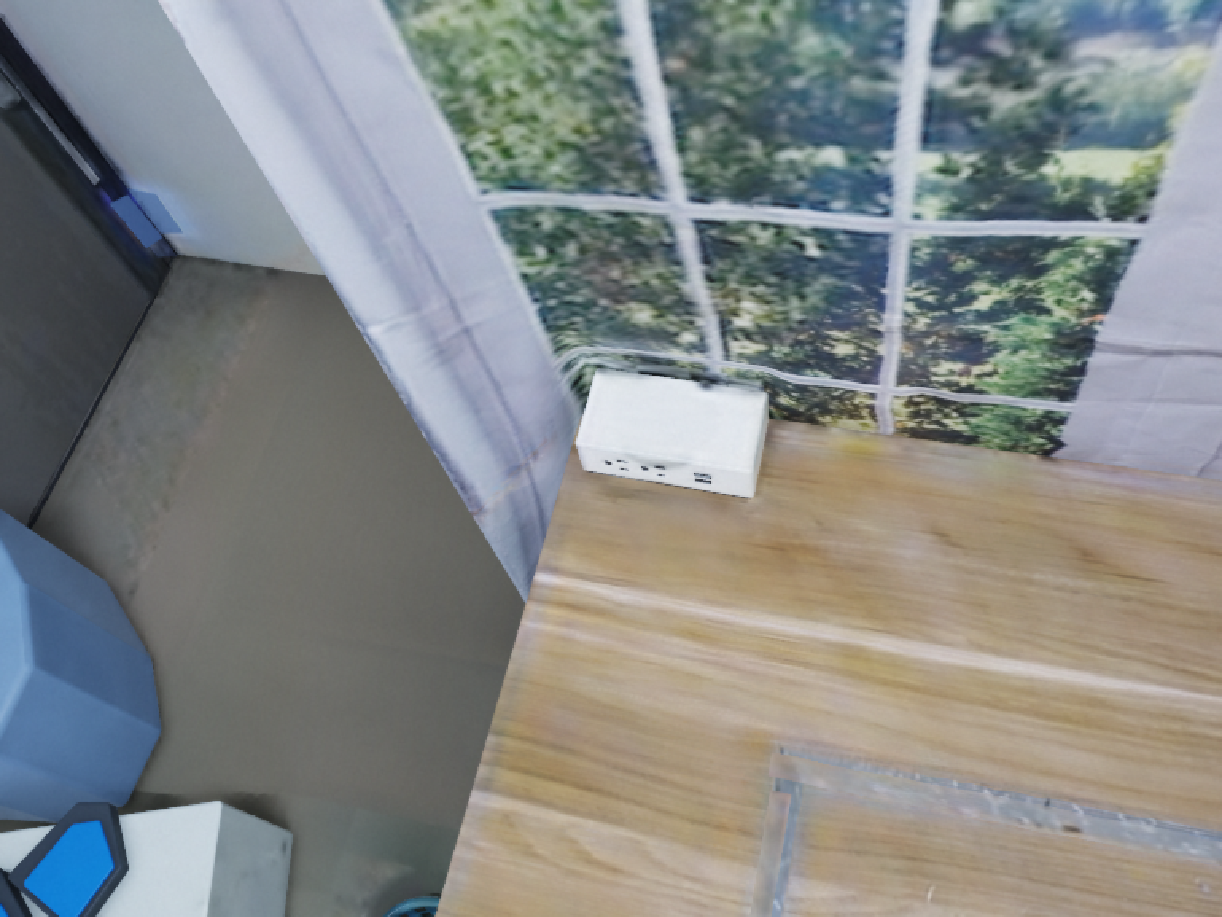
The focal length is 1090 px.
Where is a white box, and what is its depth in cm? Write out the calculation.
Pixel: (635, 443)
Edges: (582, 416), (763, 446)
Apparent size = sqrt((763 - 582)^2 + (446 - 416)^2) = 183 px
Real size ≈ 14.4 cm
Distance from the camera = focal length * real size / apparent size = 1090 * 14.4 / 183 = 85.8 cm
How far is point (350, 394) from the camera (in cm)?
202.8
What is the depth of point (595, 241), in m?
0.71
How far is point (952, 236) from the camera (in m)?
0.62
